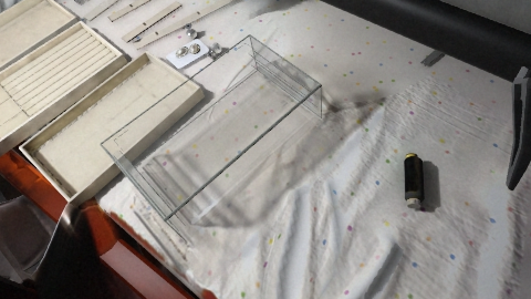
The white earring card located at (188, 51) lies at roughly 63.1 cm from the camera.
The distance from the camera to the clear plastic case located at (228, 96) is 48.1 cm.
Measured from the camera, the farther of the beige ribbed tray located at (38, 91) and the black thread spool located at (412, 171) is the beige ribbed tray.
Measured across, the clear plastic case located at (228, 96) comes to 15.5 cm.
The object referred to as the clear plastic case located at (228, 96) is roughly 23.9 cm long.
